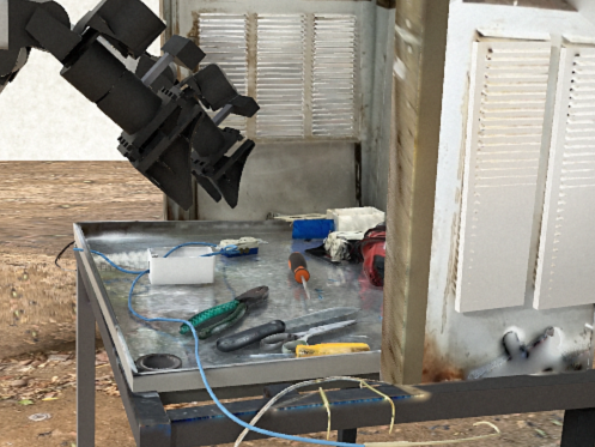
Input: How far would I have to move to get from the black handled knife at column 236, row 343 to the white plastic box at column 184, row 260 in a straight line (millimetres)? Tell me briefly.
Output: That's roughly 297 mm.
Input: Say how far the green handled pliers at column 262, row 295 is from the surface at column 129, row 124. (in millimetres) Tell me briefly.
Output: About 468 mm.
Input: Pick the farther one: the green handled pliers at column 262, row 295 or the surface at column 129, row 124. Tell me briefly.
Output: That would be the green handled pliers at column 262, row 295.
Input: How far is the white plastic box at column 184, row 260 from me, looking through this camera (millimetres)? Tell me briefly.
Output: Somewhere near 1551 mm.
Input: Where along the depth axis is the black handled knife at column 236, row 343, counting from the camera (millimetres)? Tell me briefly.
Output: It's 1290 mm away.
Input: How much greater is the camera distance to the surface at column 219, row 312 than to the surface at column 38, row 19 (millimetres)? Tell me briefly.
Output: By about 391 mm.
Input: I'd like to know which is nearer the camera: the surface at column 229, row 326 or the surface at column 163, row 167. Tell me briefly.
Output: Closer: the surface at column 163, row 167
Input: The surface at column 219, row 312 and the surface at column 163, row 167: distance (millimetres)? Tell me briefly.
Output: Just about 373 mm.
